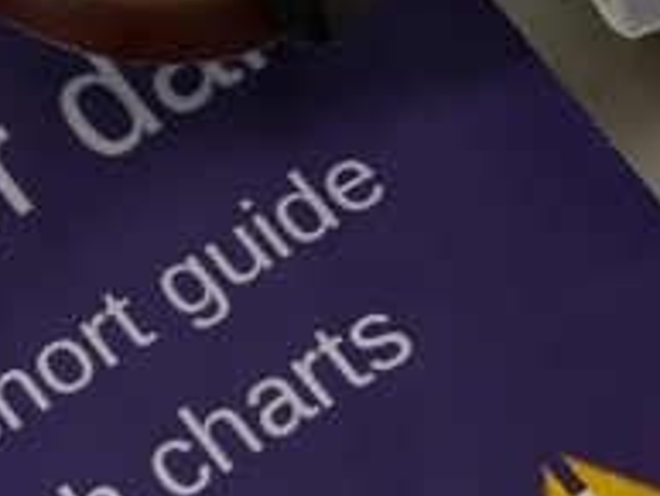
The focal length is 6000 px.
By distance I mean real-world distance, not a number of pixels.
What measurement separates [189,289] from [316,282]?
1.6 cm

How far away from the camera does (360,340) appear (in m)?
0.741

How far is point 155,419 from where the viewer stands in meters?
0.740

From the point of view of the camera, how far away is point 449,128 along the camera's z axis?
757 millimetres

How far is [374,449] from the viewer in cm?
73.2

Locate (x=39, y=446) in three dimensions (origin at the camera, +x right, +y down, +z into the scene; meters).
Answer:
(-0.036, 0.024, 0.740)

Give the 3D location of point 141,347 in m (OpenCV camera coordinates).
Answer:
(-0.023, 0.012, 0.745)

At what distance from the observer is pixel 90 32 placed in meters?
0.738

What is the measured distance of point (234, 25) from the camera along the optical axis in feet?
2.408

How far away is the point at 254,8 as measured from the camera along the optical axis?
2.403ft

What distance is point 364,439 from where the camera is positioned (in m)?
0.733

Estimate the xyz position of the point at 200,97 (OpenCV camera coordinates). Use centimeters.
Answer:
(-1.7, -1.9, 76.5)

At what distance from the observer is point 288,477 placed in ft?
2.402
